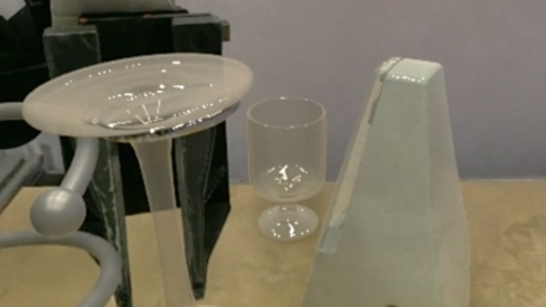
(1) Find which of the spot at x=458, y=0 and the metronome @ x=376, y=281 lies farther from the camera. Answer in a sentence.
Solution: That's the spot at x=458, y=0.
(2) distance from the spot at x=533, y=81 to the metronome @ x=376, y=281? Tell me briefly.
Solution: roughly 36.4 centimeters
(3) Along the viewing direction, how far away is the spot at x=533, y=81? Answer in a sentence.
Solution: Its depth is about 68.9 centimeters.
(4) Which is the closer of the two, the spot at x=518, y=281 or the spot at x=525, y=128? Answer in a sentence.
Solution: That's the spot at x=518, y=281.
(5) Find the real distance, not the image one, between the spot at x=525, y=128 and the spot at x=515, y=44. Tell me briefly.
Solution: Estimated: 10.2 centimeters.
